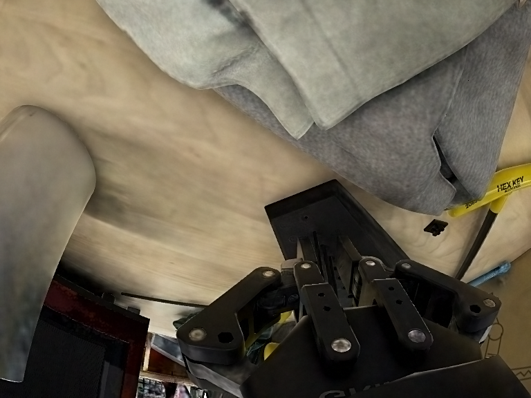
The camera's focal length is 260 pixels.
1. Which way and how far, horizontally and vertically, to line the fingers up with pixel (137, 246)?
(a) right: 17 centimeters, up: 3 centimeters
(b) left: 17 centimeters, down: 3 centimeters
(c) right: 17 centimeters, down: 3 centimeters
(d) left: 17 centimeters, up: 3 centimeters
b
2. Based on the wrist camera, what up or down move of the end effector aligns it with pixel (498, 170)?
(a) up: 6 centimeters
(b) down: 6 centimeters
a
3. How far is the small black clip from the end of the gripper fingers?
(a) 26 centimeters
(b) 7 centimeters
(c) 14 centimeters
c
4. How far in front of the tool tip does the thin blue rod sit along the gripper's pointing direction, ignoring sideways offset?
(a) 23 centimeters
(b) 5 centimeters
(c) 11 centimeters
c
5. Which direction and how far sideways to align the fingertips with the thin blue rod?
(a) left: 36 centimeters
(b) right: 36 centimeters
b
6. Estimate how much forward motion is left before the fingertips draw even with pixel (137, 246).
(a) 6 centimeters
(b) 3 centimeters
a
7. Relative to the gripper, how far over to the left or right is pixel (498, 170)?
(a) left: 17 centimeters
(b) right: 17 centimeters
b
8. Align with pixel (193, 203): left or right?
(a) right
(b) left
b
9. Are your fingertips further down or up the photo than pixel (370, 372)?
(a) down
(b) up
b
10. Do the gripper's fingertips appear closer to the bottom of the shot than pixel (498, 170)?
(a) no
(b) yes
b
